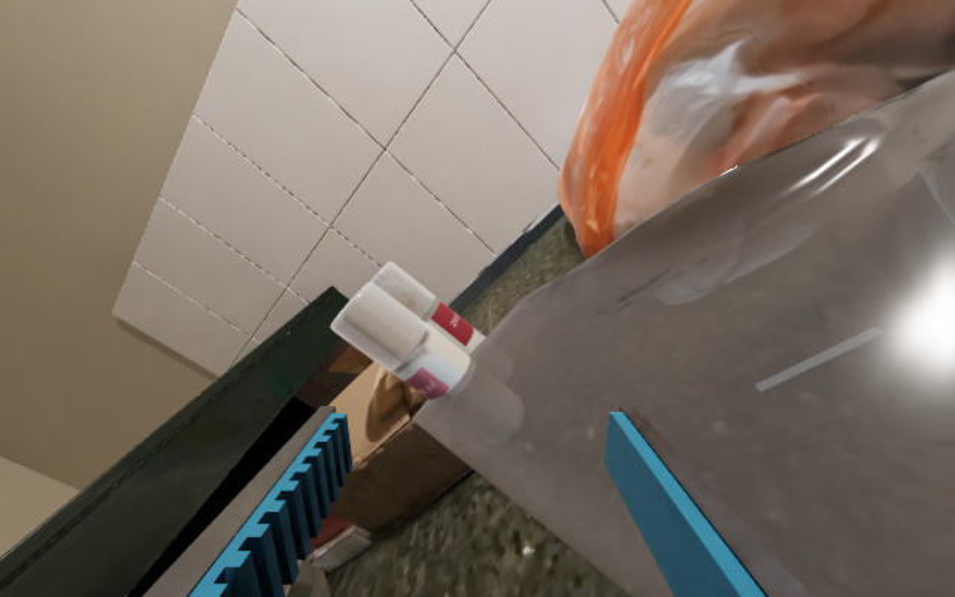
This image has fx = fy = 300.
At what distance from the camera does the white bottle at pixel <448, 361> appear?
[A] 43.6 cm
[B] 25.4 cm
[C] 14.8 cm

[B] 25.4 cm

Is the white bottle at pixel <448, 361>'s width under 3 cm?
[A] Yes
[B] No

[B] No

